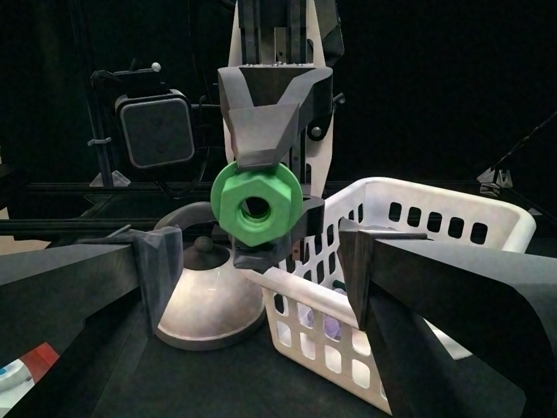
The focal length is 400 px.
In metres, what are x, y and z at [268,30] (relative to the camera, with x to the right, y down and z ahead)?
(-0.005, -0.098, 0.218)

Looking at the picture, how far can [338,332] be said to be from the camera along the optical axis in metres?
0.390

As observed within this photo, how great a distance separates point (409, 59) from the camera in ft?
2.275

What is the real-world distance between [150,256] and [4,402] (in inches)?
12.52

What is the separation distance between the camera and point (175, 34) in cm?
68.6

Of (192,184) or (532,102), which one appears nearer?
(192,184)

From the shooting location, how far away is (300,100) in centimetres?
16.3

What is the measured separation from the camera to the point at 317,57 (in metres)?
0.221

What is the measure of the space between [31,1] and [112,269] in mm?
882

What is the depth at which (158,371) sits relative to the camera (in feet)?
1.203

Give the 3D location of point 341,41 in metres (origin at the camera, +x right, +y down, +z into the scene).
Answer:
(0.056, -0.149, 0.357)

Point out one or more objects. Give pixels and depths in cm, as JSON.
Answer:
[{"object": "green toy", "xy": [282, 221], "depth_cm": 14.0}, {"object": "kettle lid", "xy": [206, 251], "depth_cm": 40.8}]

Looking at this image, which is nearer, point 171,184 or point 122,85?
point 122,85

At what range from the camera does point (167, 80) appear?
27.97 inches

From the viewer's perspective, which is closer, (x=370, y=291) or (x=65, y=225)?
(x=370, y=291)

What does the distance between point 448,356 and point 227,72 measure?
0.146 metres

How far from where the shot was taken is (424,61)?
27.28 inches

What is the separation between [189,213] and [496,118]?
0.630m
